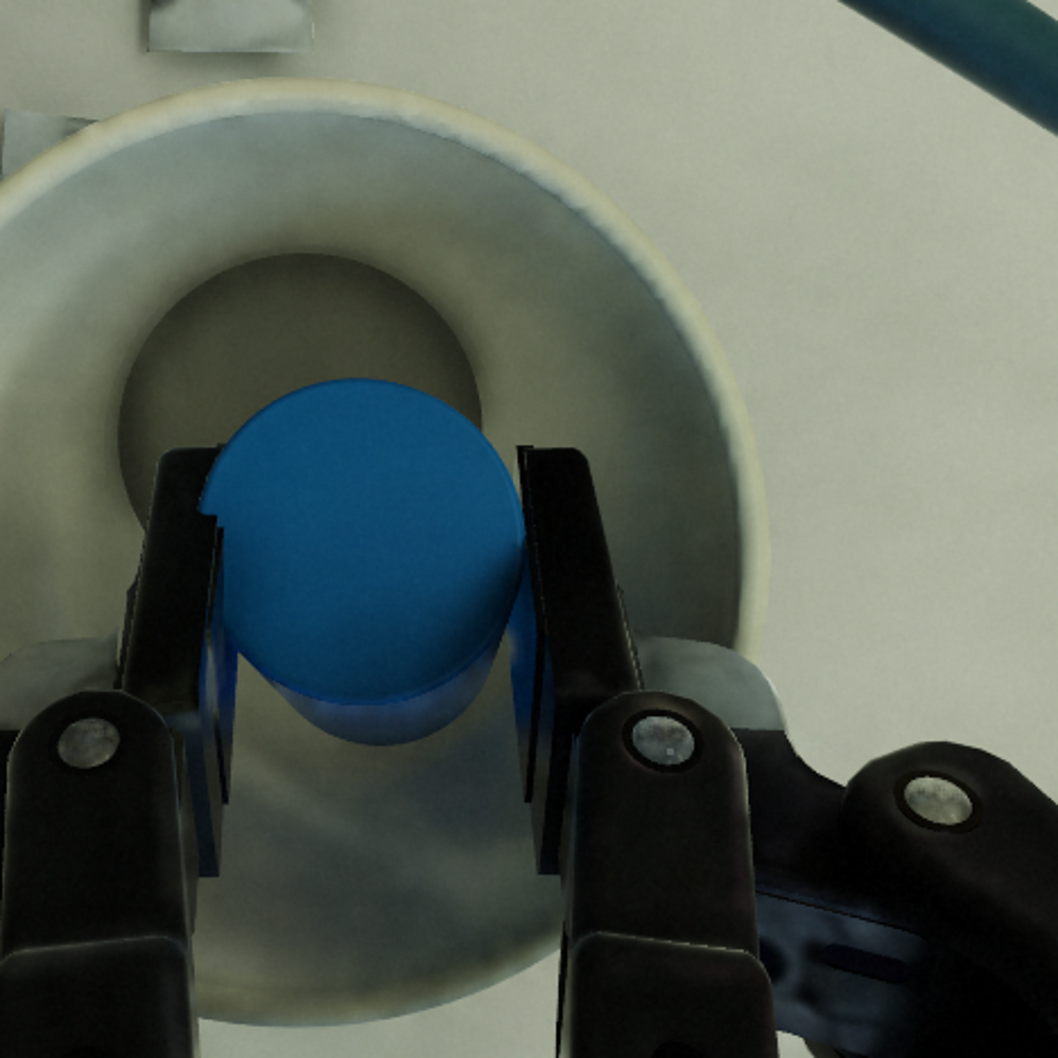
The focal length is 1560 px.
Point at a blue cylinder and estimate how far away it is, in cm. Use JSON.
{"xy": [371, 579], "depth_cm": 14.1}
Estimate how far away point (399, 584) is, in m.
0.140
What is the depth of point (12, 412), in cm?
18.8
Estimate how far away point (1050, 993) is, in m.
0.099
